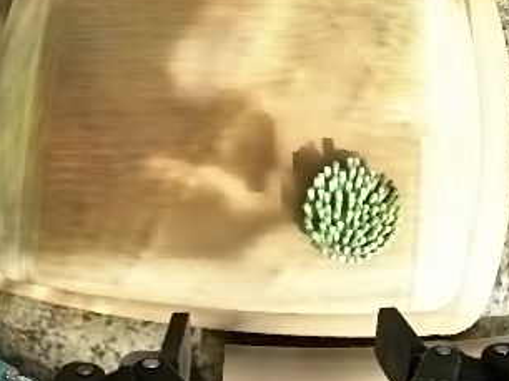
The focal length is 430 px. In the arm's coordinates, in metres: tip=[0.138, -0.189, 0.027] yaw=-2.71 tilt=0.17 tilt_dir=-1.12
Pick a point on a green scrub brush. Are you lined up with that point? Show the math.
Green scrub brush: pixel (360, 203)
Going straight down, the gripper lands at: (266, 273)
Error right in the picture: about 0.053 m
Error up in the picture: about 0.047 m
Picture right, in the arm's axes = (cos(yaw), sin(yaw)) = (cos(-2.71), sin(-2.71)) = (-0.908, -0.418)
Picture up, in the arm's axes = (-sin(yaw), cos(yaw)) = (0.418, -0.908)
Move = error right * picture right + error up * picture up = 0.053 * (-0.908, -0.418) + 0.047 * (0.418, -0.908) = (-0.028, -0.065) m
Target = tip + move = (0.138, -0.189) + (-0.028, -0.065) = (0.110, -0.254) m
Distance to move = sqrt((-0.028)^2 + (-0.065)^2) = 0.071 m
Lined up (within 0.02 m)? 0.071 >= 0.02, so no
